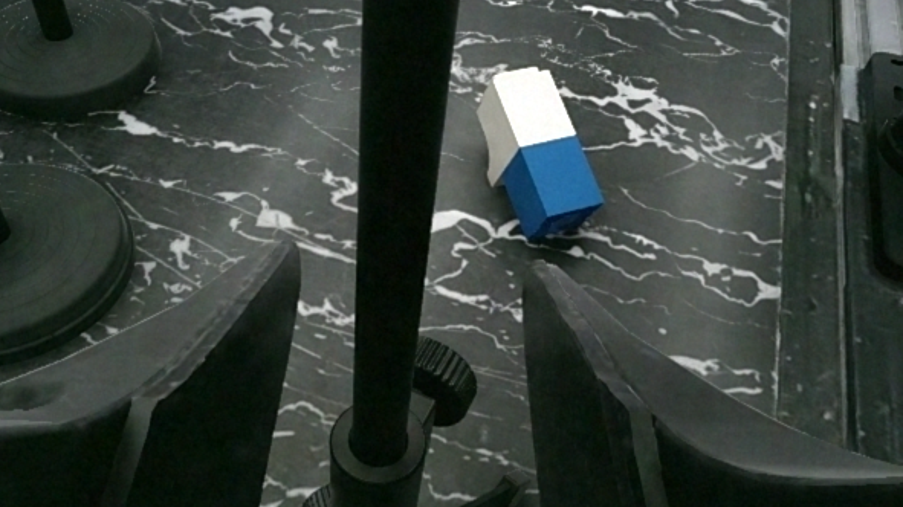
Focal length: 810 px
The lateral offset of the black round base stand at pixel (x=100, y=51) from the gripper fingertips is 195 mm left.
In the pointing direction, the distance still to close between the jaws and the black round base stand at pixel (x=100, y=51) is 271 mm.
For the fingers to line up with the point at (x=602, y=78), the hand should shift 108 mm right.
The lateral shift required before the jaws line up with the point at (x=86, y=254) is 154 mm left.
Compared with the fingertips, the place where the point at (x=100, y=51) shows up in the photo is higher.
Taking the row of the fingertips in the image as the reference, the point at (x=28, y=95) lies above it.
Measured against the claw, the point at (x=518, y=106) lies right.
